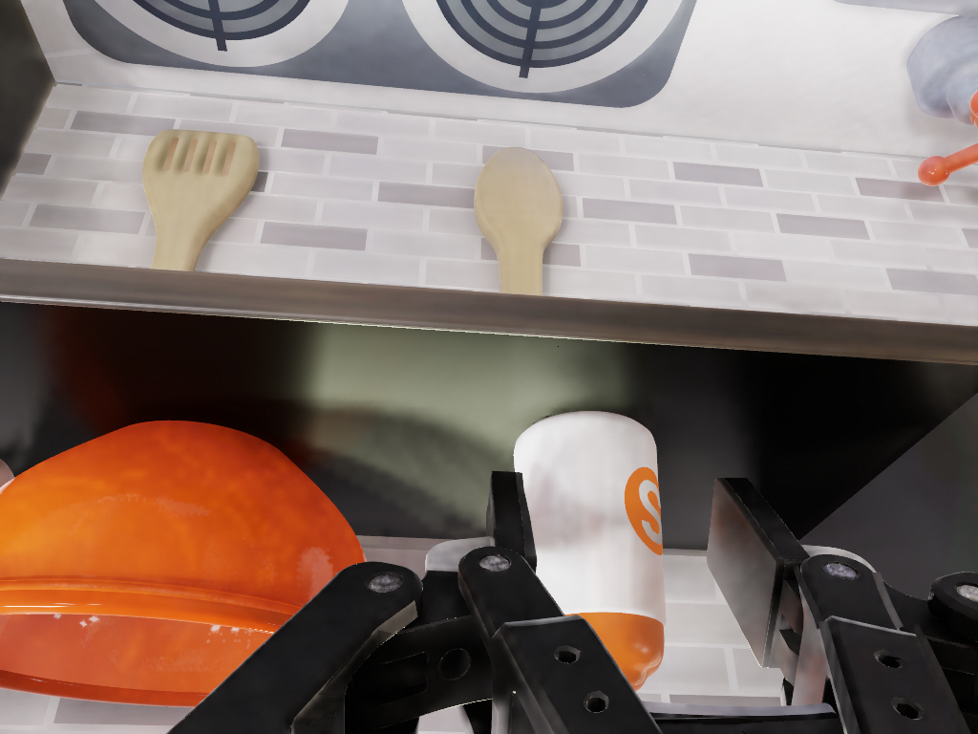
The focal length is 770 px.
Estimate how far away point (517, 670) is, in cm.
9.2
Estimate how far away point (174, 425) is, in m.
0.18
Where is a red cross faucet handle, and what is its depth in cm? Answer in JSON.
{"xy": [935, 168], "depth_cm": 31.4}
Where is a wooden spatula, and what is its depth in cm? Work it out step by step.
Location: (507, 187)
Edge pixels: (475, 221), (561, 221)
Size in pixels = 561 - 475 = 86 px
True size ~ 3.6 cm
Distance = focal length * true size / size in pixels = 770 * 3.6 / 86 = 32.2 cm
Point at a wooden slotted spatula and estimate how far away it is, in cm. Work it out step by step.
Location: (221, 179)
Edge pixels: (146, 197), (241, 204)
Size in pixels = sqrt((241 - 146)**2 + (204 - 197)**2) = 95 px
True size ~ 3.7 cm
Distance = focal length * true size / size in pixels = 770 * 3.7 / 95 = 30.0 cm
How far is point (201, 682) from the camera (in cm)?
22.1
